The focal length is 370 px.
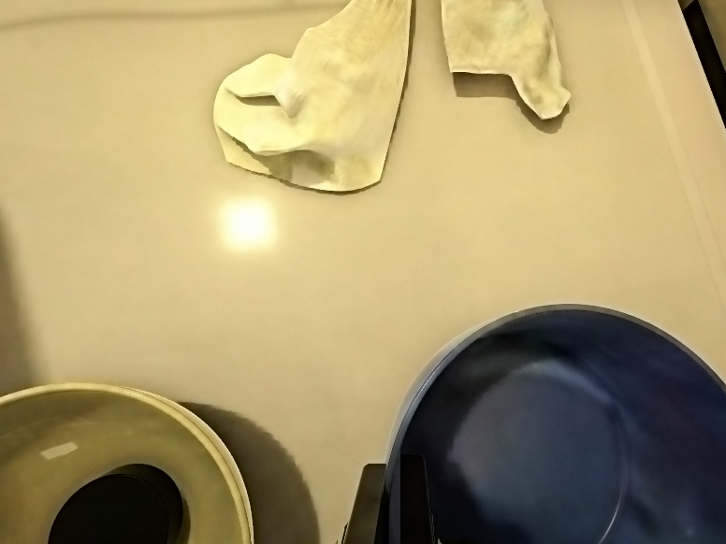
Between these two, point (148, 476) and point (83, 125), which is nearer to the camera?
point (148, 476)

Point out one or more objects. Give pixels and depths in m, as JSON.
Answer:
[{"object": "crumpled white cloth", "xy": [312, 115], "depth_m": 0.191}, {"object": "black lid", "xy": [137, 515], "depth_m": 0.184}]

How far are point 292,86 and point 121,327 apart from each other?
156mm

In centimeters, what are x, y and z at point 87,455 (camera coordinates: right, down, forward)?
(-12.8, 8.6, 19.7)

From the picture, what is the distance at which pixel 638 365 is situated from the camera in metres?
0.119

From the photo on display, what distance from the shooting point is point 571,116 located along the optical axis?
0.228 meters

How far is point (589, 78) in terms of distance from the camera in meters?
0.232

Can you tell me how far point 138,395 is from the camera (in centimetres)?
15.6

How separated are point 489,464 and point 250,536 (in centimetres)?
9.3

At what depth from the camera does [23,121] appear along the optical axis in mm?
232

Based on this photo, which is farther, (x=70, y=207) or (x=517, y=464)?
(x=70, y=207)

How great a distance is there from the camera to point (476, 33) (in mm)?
220

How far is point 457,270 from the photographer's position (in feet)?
0.703

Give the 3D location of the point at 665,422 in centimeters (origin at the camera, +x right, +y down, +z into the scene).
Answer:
(10.6, 5.2, 12.0)

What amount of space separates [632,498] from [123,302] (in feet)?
0.828

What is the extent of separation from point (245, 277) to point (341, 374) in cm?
7.6

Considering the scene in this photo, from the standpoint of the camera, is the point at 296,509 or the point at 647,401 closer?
the point at 647,401

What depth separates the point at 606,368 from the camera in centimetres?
13.3
